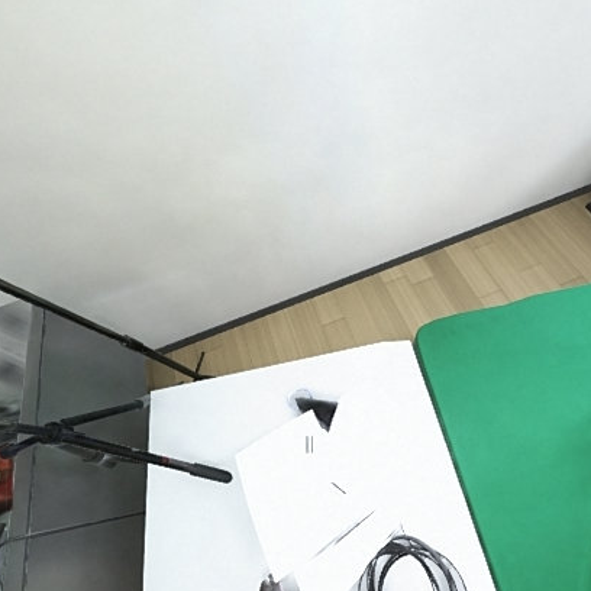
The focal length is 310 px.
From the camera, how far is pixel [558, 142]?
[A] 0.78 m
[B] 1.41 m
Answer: B
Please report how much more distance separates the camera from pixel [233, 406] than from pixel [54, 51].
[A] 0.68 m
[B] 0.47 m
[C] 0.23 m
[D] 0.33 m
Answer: C
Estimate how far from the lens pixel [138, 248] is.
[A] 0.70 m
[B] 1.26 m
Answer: B
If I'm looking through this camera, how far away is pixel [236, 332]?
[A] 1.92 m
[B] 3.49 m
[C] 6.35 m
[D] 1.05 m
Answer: A
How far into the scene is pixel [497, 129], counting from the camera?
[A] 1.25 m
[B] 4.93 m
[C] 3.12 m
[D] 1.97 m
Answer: A
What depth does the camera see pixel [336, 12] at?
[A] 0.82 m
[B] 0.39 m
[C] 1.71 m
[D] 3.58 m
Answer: A
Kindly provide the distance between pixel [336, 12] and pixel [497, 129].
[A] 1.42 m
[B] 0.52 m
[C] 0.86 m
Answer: C
